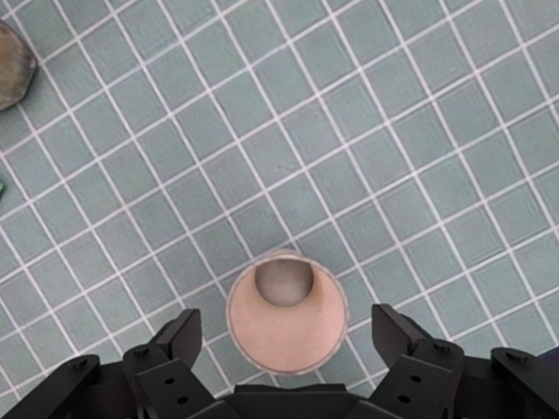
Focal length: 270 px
What is the distance between the camera and the paper cup at [303, 297]? I need it in inches. Don't use digits. Nine inches.
Can you tell how far the spot at [257, 225] is from the camera? I need it in inches. Don't use digits. Nine inches.
Would the spot at [67, 16] be more than 4.3 inches from the camera in this shot? Yep.
For this image, determine the depth of the spot at [446, 75]. I need it in inches. Don't use digits. Nine inches.
What's the depth of the spot at [402, 215] in this frame? I need it in inches. Don't use digits. Nine inches.
From the viewpoint of this shot, is the spot at [347, 90] under 4 inches away? Nope.
Say the depth of the spot at [176, 200]. I need it in inches. Don't use digits. Nine inches.
